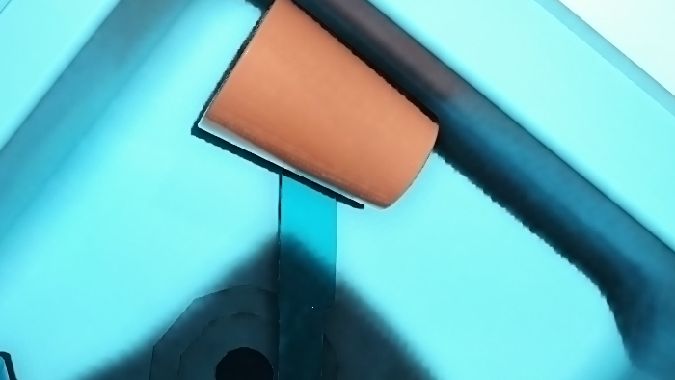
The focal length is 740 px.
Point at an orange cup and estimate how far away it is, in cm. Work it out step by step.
Pixel: (318, 93)
Endpoints: (238, 57), (421, 170)
Size in pixels = sqrt((421 - 238)^2 + (170 - 57)^2) = 215 px
True size ≈ 5.4 cm
Distance = focal length * true size / size in pixels = 740 * 5.4 / 215 = 18.6 cm
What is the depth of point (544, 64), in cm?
15.4
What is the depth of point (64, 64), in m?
0.154
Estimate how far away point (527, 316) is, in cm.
21.8
